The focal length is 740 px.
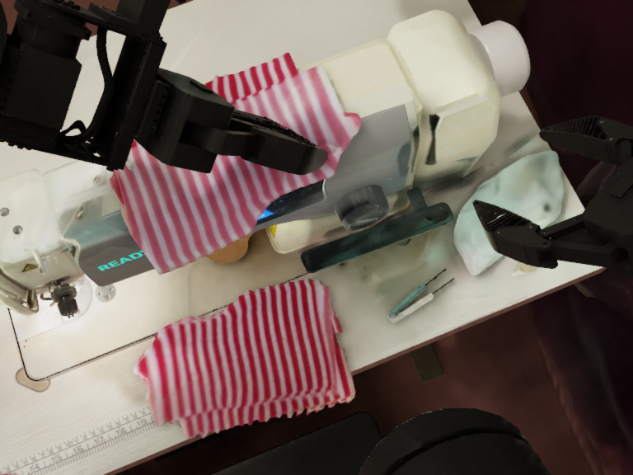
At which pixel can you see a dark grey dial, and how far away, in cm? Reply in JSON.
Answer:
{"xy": [354, 216], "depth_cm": 77.4}

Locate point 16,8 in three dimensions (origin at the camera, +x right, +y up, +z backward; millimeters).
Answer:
(-193, 147, -473)

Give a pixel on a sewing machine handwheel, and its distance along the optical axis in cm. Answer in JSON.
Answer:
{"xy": [508, 46], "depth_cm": 74.9}

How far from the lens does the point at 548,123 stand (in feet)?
5.684

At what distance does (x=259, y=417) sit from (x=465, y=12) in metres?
0.600

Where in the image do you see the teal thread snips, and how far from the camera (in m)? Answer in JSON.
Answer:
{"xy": [414, 307], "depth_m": 0.864}

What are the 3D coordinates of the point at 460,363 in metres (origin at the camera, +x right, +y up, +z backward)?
(0.310, -0.271, -1.588)

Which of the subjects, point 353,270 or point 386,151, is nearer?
point 386,151

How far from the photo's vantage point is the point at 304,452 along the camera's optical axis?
1264 millimetres

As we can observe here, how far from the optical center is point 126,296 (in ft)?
2.918

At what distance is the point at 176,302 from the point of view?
885mm

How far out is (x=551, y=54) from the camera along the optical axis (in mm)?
1622

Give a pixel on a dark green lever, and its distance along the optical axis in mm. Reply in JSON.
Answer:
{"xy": [330, 255], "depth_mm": 827}

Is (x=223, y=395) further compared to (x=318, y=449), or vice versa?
(x=318, y=449)

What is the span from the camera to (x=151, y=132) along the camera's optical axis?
0.529 metres

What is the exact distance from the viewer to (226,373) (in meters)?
0.852

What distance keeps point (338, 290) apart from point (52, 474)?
1.264 ft

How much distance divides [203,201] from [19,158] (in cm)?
40.2

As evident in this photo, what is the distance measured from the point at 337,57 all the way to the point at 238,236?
21.0cm

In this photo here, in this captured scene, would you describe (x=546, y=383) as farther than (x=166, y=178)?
Yes

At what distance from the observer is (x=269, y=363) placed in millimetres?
855
